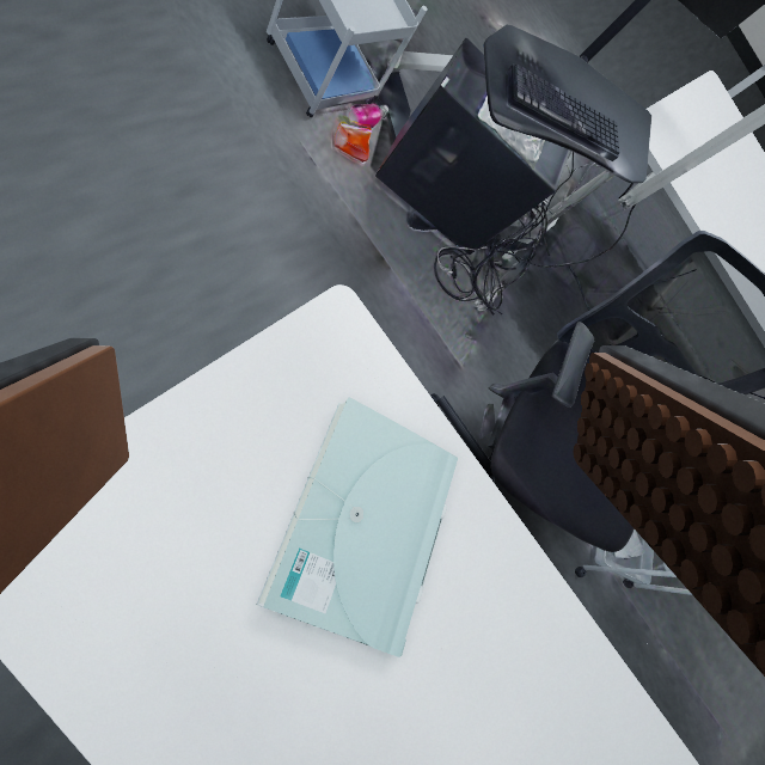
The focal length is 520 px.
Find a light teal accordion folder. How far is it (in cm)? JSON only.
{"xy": [330, 562], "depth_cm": 77.7}
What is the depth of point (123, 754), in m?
0.636
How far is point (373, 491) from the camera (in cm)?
83.3
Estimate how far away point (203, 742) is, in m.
0.677
